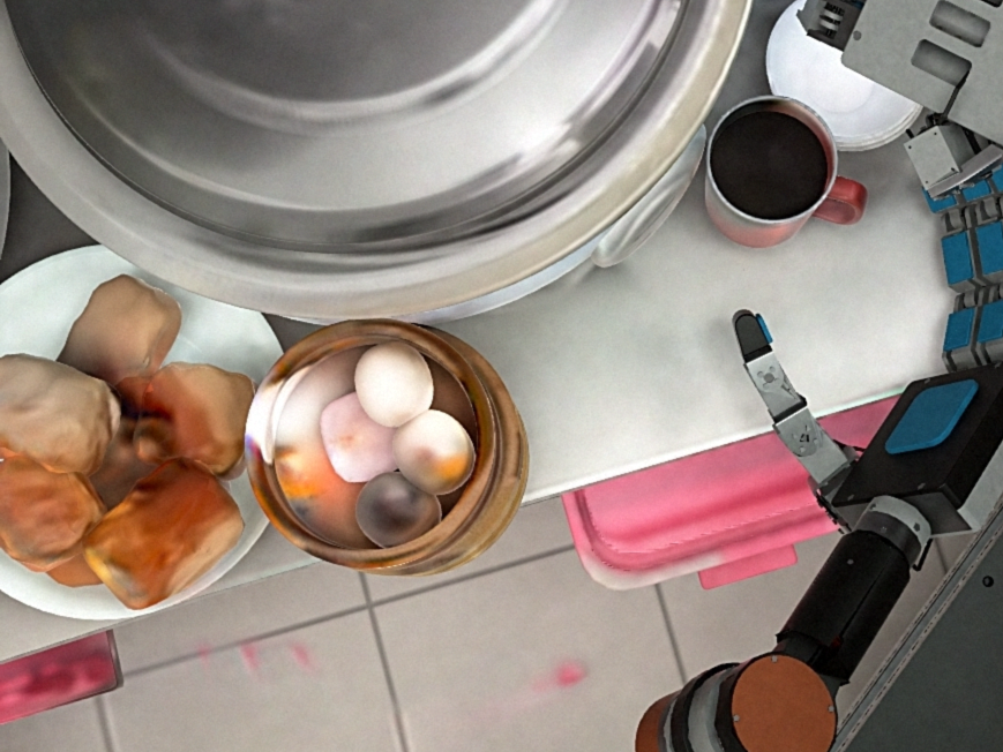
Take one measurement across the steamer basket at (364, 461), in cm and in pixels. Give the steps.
Real size ≈ 14.8 cm
Edge pixels: (244, 444), (502, 444)
Apparent size = 502 - 244 = 258 px
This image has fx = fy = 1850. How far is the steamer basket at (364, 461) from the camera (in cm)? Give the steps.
Distance from the camera = focal length * real size / apparent size = 1850 * 14.8 / 258 = 106.1 cm
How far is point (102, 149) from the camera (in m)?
1.009
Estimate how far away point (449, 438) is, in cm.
105.8
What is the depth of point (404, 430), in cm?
106.3
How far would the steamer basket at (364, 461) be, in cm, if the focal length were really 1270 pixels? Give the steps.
Distance from the camera = focal length * real size / apparent size = 1270 * 14.8 / 258 = 72.9 cm
